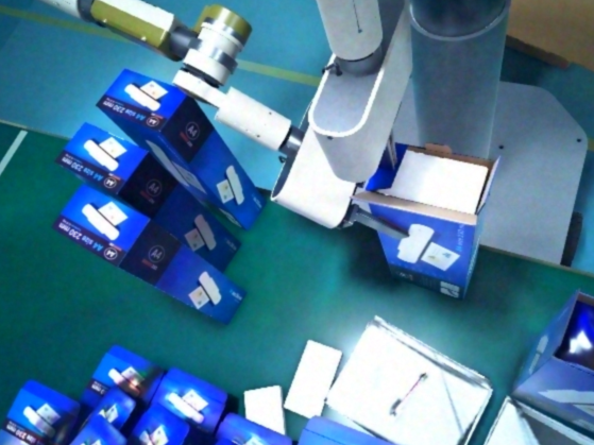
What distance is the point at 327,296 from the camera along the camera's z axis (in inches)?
35.91

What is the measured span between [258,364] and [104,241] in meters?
0.385

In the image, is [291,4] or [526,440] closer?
[526,440]

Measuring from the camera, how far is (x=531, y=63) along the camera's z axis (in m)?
1.759

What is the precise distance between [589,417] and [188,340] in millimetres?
663

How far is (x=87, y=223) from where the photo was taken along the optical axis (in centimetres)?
66.0

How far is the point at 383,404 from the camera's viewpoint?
29.94 inches

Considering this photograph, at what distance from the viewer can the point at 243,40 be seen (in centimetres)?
56.2

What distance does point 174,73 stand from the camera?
2.198 m

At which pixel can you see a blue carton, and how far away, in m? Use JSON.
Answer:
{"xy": [440, 257], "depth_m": 0.687}

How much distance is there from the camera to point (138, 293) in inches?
40.16

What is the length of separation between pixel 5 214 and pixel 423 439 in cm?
104.3

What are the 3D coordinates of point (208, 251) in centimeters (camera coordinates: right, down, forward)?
(-15.9, 5.2, 91.2)

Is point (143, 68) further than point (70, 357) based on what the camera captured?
Yes

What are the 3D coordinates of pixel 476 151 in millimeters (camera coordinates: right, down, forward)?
(374, -148, 1036)

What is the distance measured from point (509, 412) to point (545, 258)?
509 millimetres

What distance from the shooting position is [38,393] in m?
0.835

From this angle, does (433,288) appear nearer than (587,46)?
Yes
